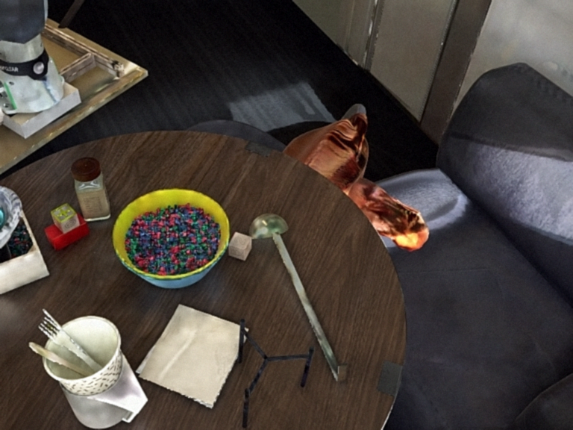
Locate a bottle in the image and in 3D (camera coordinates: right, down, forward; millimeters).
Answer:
(89,203), at (-323, -19, 968)

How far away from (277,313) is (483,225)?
1.240 metres

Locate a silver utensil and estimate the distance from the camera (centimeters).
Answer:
(273, 225), 95.2 centimeters

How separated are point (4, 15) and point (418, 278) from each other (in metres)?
1.348

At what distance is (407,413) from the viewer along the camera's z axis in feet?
5.222

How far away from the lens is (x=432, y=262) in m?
1.801

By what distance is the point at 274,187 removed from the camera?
1080mm

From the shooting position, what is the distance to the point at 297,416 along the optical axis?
2.630ft

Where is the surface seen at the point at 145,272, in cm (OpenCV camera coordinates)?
(-20.1, 8.3, 84.8)

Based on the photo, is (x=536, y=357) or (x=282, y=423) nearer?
(x=282, y=423)

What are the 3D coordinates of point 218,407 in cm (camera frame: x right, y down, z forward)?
(-9.2, 26.1, 80.2)

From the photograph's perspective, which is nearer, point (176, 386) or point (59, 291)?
point (176, 386)

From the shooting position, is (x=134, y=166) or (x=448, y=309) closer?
(x=134, y=166)

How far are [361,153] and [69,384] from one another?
99.0 cm

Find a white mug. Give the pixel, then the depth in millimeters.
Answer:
(125, 404), 711 millimeters

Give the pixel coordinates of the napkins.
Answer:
[173,364]

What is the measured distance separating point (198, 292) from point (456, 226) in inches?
47.27

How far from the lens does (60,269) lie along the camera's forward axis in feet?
3.063

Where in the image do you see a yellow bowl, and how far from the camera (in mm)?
(196, 198), 962 mm

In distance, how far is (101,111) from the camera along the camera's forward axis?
2.747 metres

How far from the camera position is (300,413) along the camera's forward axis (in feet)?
2.640

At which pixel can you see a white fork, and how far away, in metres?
[60,337], 0.706 metres

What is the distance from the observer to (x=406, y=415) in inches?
63.01
